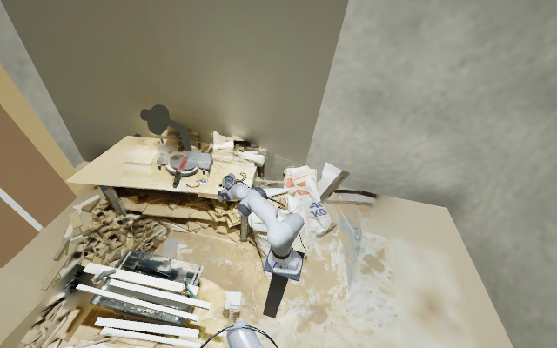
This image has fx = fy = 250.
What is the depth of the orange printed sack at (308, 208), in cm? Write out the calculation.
Physical span ≈ 76.0 cm
Opposite edges: (297, 167), (316, 234)
Span in the image = sqrt((316 - 297)^2 + (234 - 167)^2) = 70 px
Depth = focal length * physical span / span in the image = 250 * 76.0 / 70 = 271.4 cm
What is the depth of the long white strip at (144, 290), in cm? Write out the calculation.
Physical span ≈ 57.6 cm
Opposite edges: (109, 282), (210, 306)
Span in the image = sqrt((210 - 109)^2 + (306 - 282)^2) = 104 px
Depth = focal length * physical span / span in the image = 250 * 57.6 / 104 = 138.5 cm
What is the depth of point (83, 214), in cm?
223.3
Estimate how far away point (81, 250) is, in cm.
202.2
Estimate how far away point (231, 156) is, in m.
2.381
